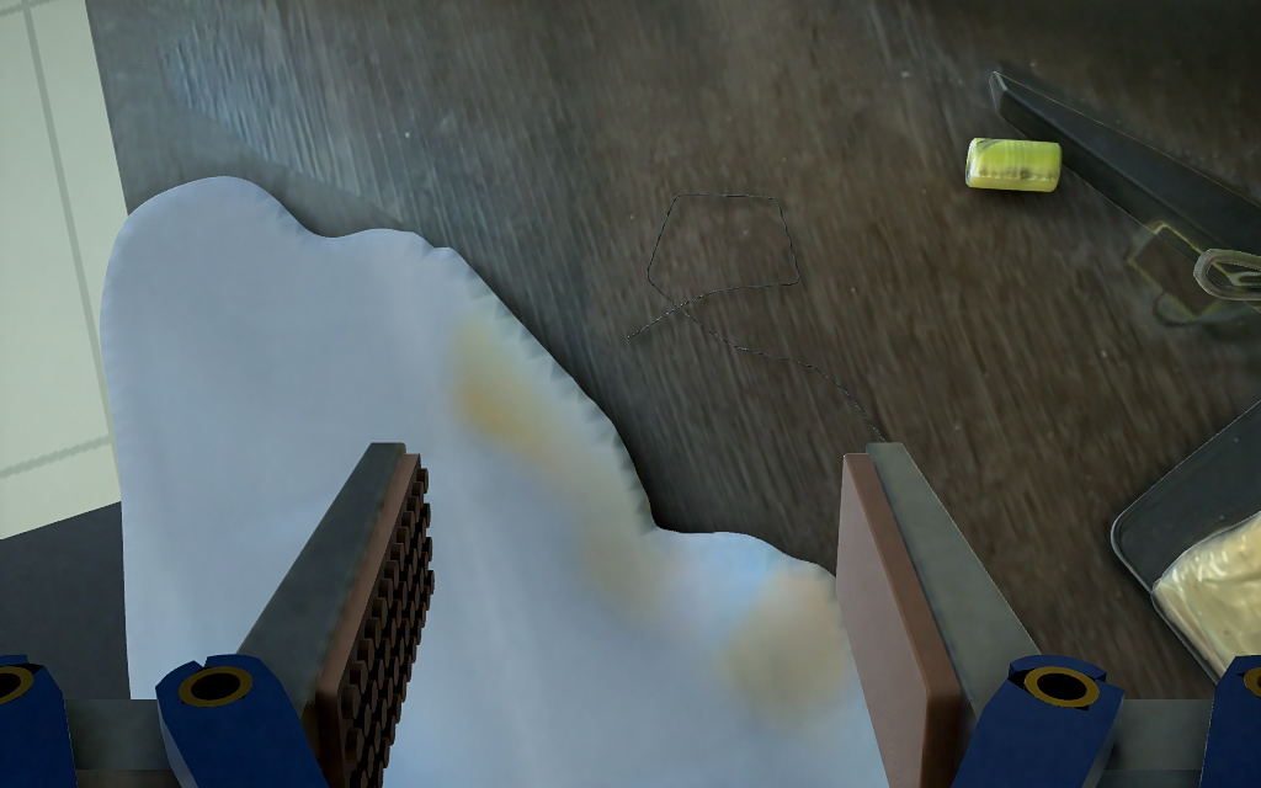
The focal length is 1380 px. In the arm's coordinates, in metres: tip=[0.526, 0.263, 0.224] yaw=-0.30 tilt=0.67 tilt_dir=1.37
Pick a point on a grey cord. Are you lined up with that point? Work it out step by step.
Grey cord: pixel (1225, 255)
Going straight down, the gripper lands at: (688, 646)
Gap right in the picture ≈ 0.126 m
Gap up in the picture ≈ 0.084 m
Picture right, in the arm's axes = (cos(yaw), sin(yaw)) = (cos(-0.30), sin(-0.30)) = (0.955, -0.296)
Picture up, in the arm's axes = (-sin(yaw), cos(yaw)) = (0.296, 0.955)
Move = gap right · picture right + gap up · picture up = 0.126 · (0.955, -0.296) + 0.084 · (0.296, 0.955) = (0.145, 0.043) m
New position = tip + move = (0.526, 0.263) + (0.145, 0.043) = (0.671, 0.306) m
Distance to move = √(0.145² + 0.043²) = 0.151 m
Lined up (within 0.02 m)? 0.151 ≥ 0.02, so no
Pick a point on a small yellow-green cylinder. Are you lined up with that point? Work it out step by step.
Small yellow-green cylinder: pixel (1023, 170)
Going straight down, the gripper lands at: (688, 646)
Gap right in the picture ≈ 0.089 m
Gap up in the picture ≈ 0.121 m
Picture right, in the arm's axes = (cos(yaw), sin(yaw)) = (cos(-0.30), sin(-0.30)) = (0.955, -0.296)
Picture up, in the arm's axes = (-sin(yaw), cos(yaw)) = (0.296, 0.955)
Move = gap right · picture right + gap up · picture up = 0.089 · (0.955, -0.296) + 0.121 · (0.296, 0.955) = (0.121, 0.089) m
New position = tip + move = (0.526, 0.263) + (0.121, 0.089) = (0.647, 0.352) m
Distance to move = √(0.121² + 0.089²) = 0.150 m
Lined up (within 0.02 m)? 0.150 ≥ 0.02, so no
